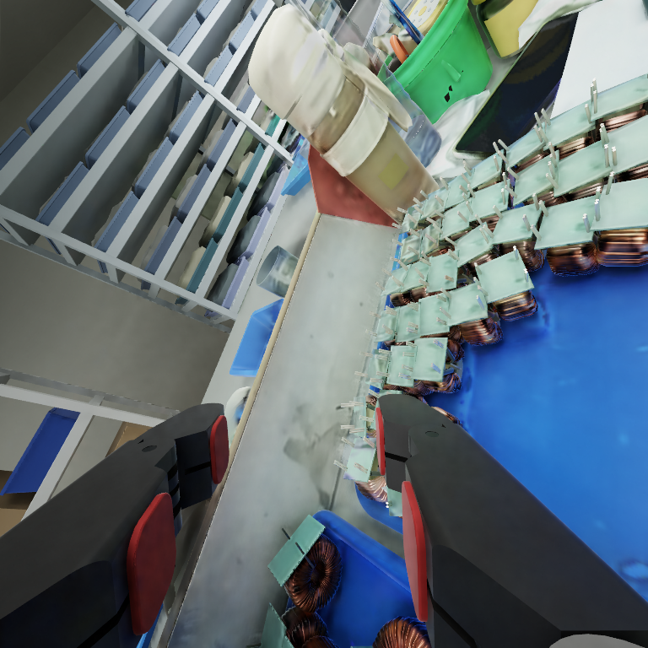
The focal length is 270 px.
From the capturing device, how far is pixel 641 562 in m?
0.127

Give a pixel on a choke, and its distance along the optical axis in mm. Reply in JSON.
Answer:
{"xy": [475, 310], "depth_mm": 197}

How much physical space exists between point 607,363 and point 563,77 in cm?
28.9

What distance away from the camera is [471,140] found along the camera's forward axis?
0.323 meters

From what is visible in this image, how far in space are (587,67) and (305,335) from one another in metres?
0.362

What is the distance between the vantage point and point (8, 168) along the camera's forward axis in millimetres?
1213

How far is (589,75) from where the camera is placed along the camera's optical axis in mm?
248

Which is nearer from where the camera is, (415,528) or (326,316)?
(415,528)

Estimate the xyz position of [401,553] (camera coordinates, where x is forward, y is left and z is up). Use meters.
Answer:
(0.212, -0.060, -0.178)

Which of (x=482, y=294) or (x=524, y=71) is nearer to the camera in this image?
(x=482, y=294)

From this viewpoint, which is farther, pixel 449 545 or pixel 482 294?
pixel 482 294

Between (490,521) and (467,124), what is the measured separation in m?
0.441

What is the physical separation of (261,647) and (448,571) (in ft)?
0.810

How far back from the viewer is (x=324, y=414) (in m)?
0.294

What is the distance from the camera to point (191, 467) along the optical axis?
0.471 ft

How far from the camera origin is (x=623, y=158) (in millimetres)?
162

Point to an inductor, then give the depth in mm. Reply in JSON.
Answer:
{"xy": [310, 574], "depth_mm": 221}

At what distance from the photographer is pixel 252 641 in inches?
8.97

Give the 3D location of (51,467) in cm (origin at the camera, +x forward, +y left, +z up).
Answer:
(120.3, 119.9, -63.0)

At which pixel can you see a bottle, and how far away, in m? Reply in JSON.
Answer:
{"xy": [367, 132], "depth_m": 0.280}
